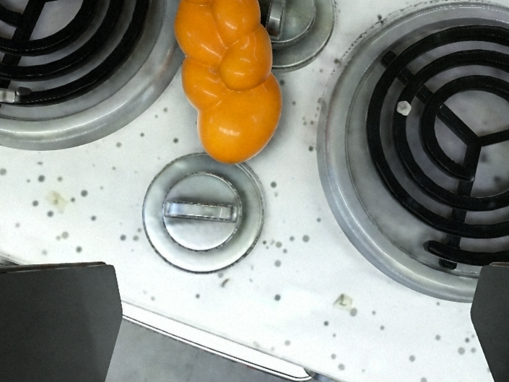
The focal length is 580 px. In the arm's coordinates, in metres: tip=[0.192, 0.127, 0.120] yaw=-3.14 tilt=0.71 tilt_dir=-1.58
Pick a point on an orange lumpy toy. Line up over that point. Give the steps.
Orange lumpy toy: at (216, 48)
Spot straight below the gripper: (276, 254)
Error right in the picture ≈ -0.025 m
Error up in the picture ≈ 0.083 m
Picture right, in the arm's axes = (cos(yaw), sin(yaw)) = (cos(-3.14), sin(-3.14)) = (-1.000, -0.002)
Picture up, in the arm's axes = (-sin(yaw), cos(yaw)) = (0.002, -1.000)
Move = error right × picture right + error up × picture up = -0.025 × (-1.000, -0.002) + 0.083 × (0.002, -1.000) = (0.025, -0.083) m
New position = tip + move = (0.192, 0.127) + (0.025, -0.083) = (0.217, 0.044) m
Length of the move = √(0.025² + (-0.083)²) = 0.087 m
Lined up to begin with (within 0.02 m)? 0.087 ≥ 0.02, so no
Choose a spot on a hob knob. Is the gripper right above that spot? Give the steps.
Hob knob: at (190, 212)
Spot straight below the gripper: (276, 254)
Error right in the picture ≈ -0.035 m
Error up in the picture ≈ 0.017 m
Picture right, in the arm's axes = (cos(yaw), sin(yaw)) = (cos(-3.14), sin(-3.14)) = (-1.000, -0.002)
Picture up, in the arm's axes = (-sin(yaw), cos(yaw)) = (0.002, -1.000)
Move = error right × picture right + error up × picture up = -0.035 × (-1.000, -0.002) + 0.017 × (0.002, -1.000) = (0.035, -0.017) m
New position = tip + move = (0.192, 0.127) + (0.035, -0.017) = (0.227, 0.110) m
Length of the move = √(0.035² + (-0.017)²) = 0.039 m
Lined up (within 0.02 m)? 0.039 ≥ 0.02, so no
